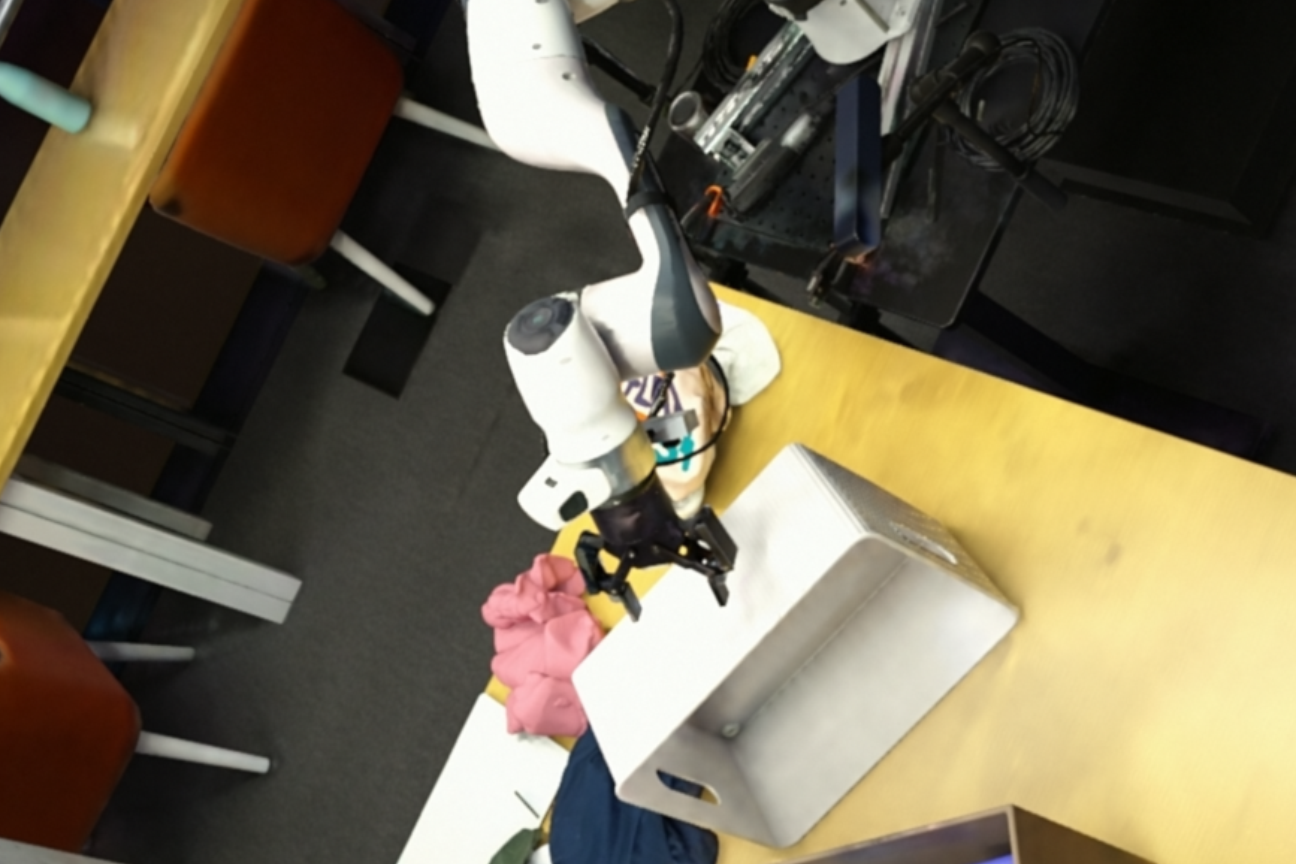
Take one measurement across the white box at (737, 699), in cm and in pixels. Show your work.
Physical size: about 42.7 cm
Opposite edges: (633, 804), (924, 512)
Size in the image = sqrt((924 - 633)^2 + (804 - 512)^2) = 412 px
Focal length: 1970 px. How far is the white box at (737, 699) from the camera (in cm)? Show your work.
Depth = focal length * physical size / size in the image = 1970 * 42.7 / 412 = 204.2 cm
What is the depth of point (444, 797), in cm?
253.3
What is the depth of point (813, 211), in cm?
245.6
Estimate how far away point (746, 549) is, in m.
1.974
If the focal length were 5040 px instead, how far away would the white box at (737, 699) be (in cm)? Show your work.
Depth = focal length * physical size / size in the image = 5040 * 42.7 / 412 = 522.3 cm
